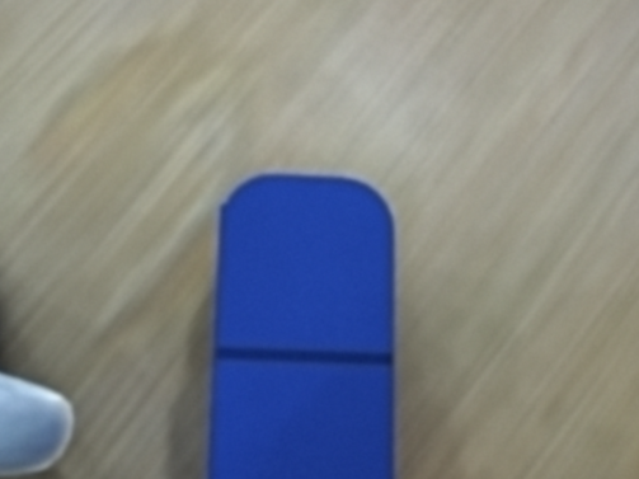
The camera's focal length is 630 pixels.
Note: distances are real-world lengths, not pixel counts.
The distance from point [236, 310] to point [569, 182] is 4.5 inches.
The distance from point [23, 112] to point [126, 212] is 1.5 inches.
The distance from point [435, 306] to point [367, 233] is 2.6 inches.
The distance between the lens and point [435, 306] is 6.4 inches.
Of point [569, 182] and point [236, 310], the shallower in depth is point [236, 310].
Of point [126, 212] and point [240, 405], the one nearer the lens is point [240, 405].
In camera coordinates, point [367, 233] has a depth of 4.1 inches.
